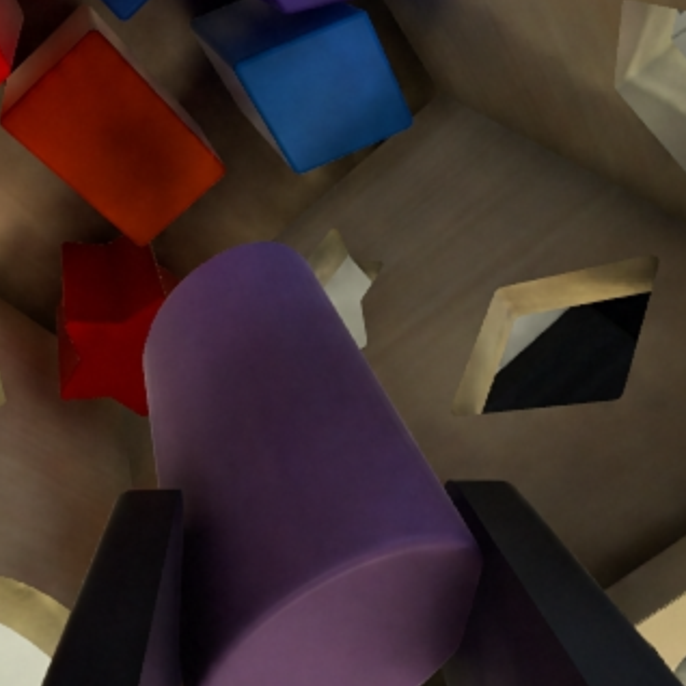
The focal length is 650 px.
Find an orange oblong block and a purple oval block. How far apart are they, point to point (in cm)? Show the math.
Orange oblong block: at (52, 98), depth ≈ 11.7 cm
Purple oval block: at (307, 469), depth ≈ 6.0 cm
Offset in the image plane ≈ 6.5 cm
Depth offset = 11.7 - 6.0 = 5.7 cm
Distance = √(offset in the image plane² + depth offset²) = √(6.5² + 5.7²) = 8.6 cm
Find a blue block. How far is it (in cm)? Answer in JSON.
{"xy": [335, 72], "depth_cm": 11.6}
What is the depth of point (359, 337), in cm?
22.0
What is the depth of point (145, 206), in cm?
13.3
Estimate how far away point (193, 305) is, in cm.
9.0
